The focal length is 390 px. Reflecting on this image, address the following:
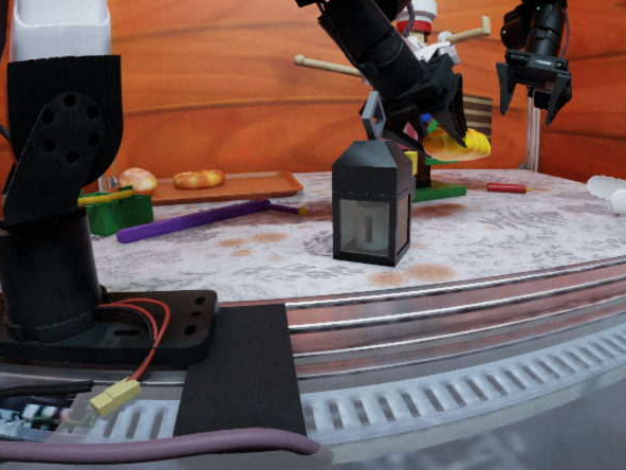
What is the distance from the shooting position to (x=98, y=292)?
203mm

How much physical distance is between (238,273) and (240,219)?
0.620 ft

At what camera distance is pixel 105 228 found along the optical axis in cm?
42.5

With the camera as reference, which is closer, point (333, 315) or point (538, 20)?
point (333, 315)

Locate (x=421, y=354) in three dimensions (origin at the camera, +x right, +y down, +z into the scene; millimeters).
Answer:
(54, 61, 186)

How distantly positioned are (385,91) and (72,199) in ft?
0.995

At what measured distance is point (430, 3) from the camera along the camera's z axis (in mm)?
510

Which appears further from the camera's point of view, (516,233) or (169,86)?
(169,86)

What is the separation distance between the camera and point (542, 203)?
0.544 meters

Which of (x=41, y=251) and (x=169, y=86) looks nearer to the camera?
(x=41, y=251)

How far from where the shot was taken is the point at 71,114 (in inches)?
6.07

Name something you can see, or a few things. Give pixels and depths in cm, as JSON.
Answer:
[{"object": "yellow fake bread", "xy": [453, 150], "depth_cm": 39.5}, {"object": "lantern", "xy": [380, 219], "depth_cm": 31.1}, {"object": "curved bread", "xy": [181, 181], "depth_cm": 71.3}, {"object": "brown tray", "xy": [245, 187], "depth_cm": 72.1}, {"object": "pole", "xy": [158, 231], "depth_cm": 42.6}]

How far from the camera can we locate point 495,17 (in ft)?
3.038

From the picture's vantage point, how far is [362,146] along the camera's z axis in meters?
0.311

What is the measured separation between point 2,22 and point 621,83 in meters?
1.057

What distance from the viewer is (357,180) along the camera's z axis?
0.309 meters

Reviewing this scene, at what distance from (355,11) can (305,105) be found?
652mm

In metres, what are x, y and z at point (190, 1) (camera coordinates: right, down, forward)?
(-0.327, -0.590, 0.836)
